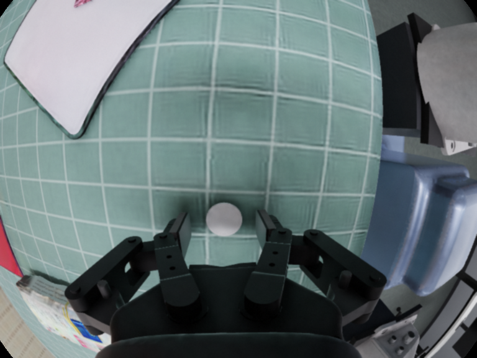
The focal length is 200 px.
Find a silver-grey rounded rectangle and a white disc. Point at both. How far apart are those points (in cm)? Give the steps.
Silver-grey rounded rectangle: at (76, 71), depth ≈ 11.5 cm
White disc: at (230, 215), depth ≈ 15.4 cm
Gap across the image ≈ 18.5 cm
Depth gap = 15.4 − 11.5 = 3.9 cm
Distance = √(gap across the image² + depth gap²) = √(18.5² + 3.9²) = 18.9 cm
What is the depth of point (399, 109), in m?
0.179
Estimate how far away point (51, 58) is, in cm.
10.7
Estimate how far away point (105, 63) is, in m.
0.118
